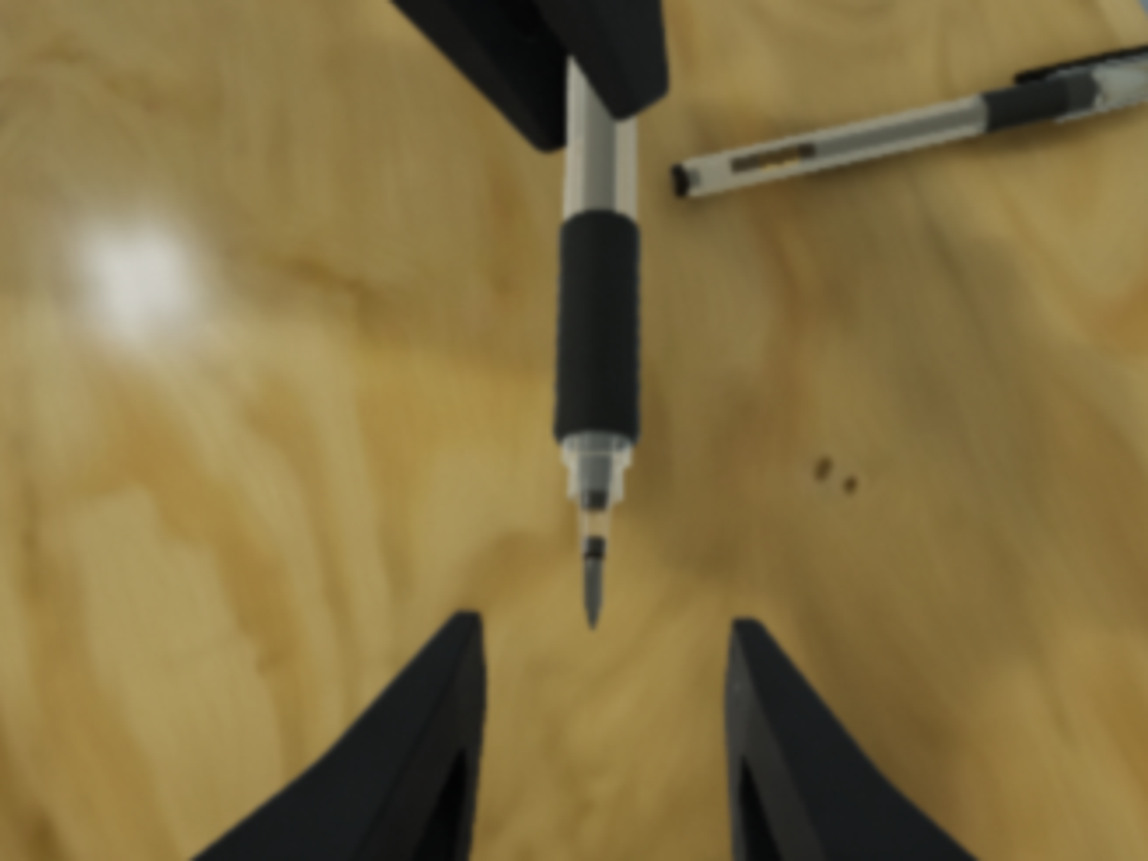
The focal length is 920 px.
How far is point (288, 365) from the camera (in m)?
0.235
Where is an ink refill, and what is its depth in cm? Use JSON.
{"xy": [600, 502], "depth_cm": 10.9}
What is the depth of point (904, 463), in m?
0.223
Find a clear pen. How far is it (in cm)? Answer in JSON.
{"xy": [726, 166], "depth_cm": 23.9}
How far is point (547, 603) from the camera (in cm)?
21.4
